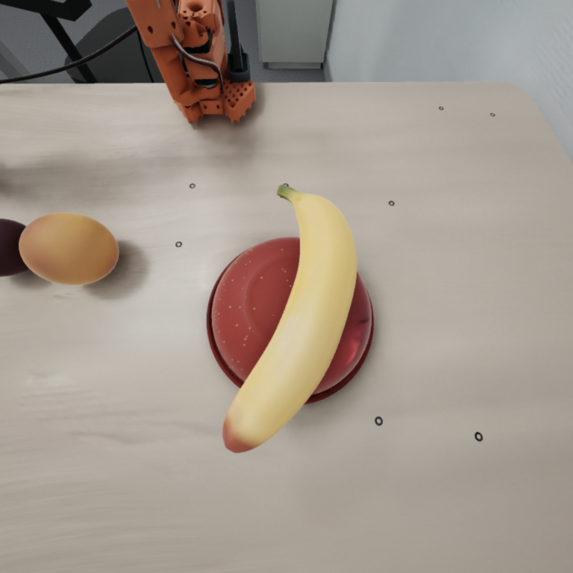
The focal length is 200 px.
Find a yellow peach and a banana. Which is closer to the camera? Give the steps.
Yellow peach: at (51, 241), depth ≈ 15.5 cm
Banana: at (307, 307), depth ≈ 11.0 cm
Depths: 11.0 < 15.5
Answer: banana
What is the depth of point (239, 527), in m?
0.155
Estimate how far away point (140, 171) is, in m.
0.247
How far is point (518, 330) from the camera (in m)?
0.208
